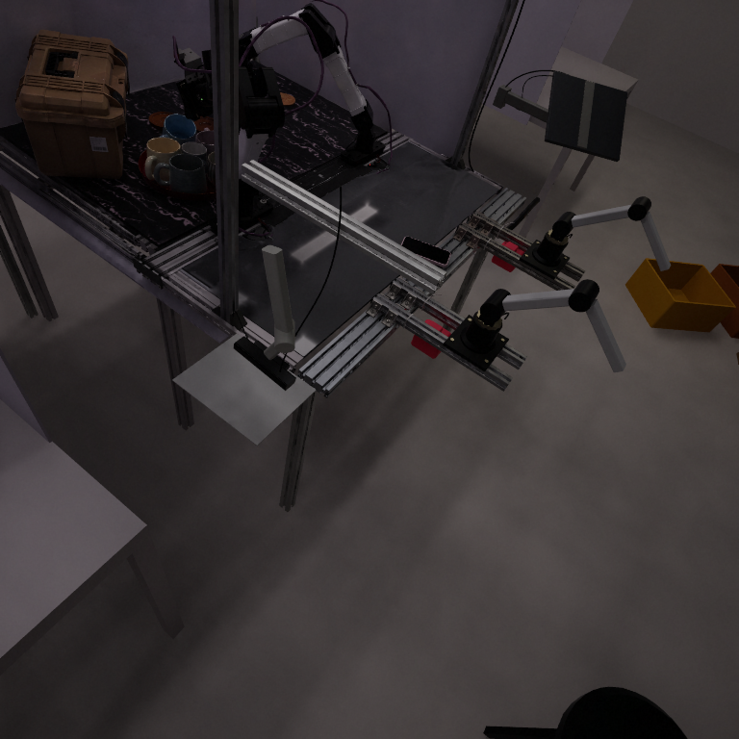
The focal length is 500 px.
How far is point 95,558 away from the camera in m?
0.811

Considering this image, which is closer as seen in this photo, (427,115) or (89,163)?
(89,163)

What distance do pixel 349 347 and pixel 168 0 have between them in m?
1.487

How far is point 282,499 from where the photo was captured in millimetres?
1668

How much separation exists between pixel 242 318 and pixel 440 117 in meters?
1.210

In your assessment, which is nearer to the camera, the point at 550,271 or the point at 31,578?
the point at 31,578

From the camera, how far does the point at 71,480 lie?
0.881m

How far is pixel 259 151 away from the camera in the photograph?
48.04 inches

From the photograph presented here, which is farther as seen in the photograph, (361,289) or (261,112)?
(361,289)

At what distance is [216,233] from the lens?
138.4cm

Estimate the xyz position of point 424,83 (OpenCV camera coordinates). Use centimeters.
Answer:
(20.2, -104.3, 181.6)

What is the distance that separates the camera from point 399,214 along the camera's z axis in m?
1.622

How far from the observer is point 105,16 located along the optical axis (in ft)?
5.247

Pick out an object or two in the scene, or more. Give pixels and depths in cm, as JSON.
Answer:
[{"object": "grey green cup", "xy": [188, 176], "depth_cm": 139.0}, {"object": "tan toolbox", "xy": [53, 86], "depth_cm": 126.5}]

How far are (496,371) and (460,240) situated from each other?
563 millimetres

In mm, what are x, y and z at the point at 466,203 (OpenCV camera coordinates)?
(339, -582, 1746)

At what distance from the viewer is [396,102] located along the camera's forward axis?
191.8cm

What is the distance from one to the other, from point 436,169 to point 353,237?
1.196 metres
